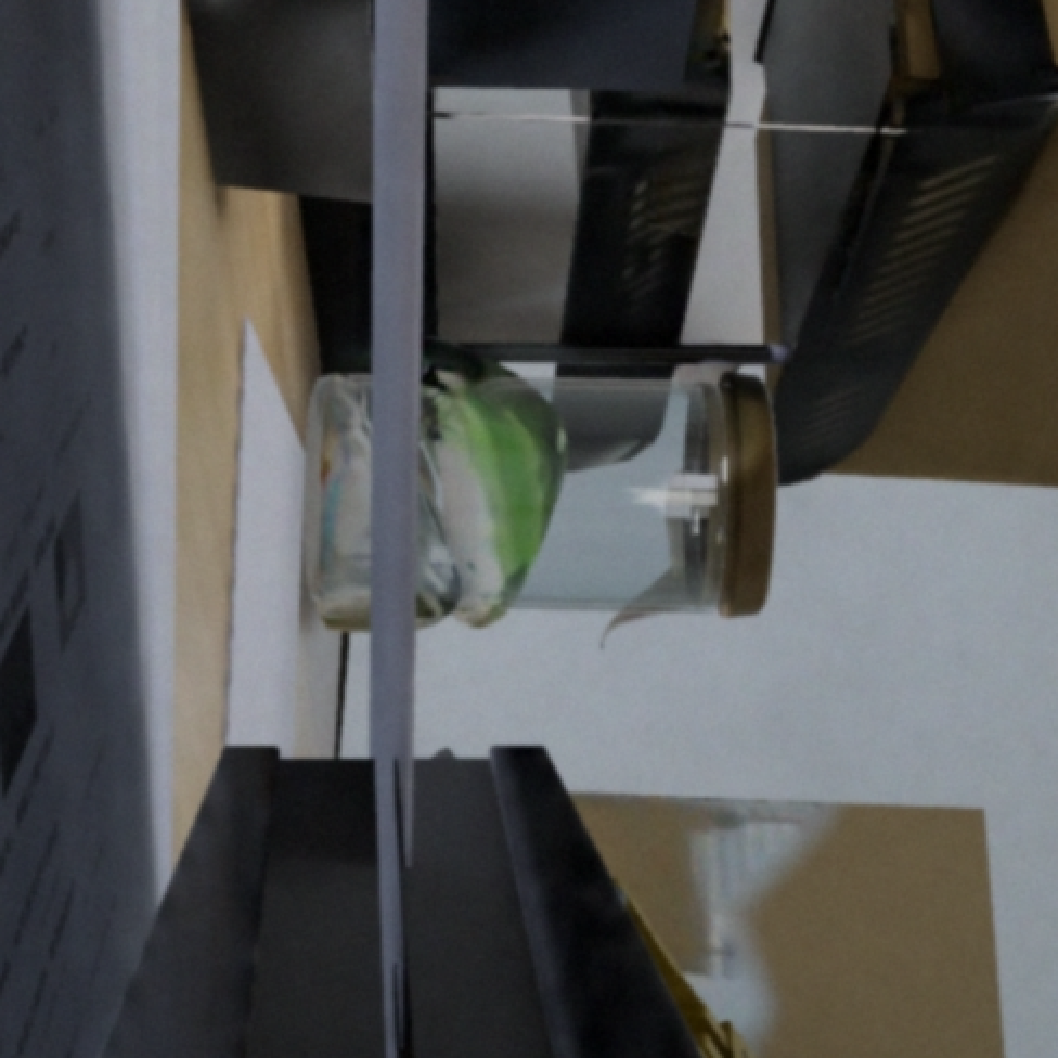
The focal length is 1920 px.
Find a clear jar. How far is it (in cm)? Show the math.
Position in the image: (601, 449)
Endpoints: (570, 611), (574, 377)
Apparent size = √((574 - 570)² + (611 - 377)²) = 234 px
Physical size ≈ 9.8 cm
Distance = focal length · physical size / apparent size = 1920 · 9.8 / 234 = 80.4 cm
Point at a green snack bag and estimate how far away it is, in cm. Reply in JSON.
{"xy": [449, 369], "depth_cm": 81.0}
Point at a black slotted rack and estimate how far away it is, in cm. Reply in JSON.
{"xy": [905, 152], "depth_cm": 71.5}
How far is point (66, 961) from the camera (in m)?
0.297
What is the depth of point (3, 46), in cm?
24.7
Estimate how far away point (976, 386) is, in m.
0.904
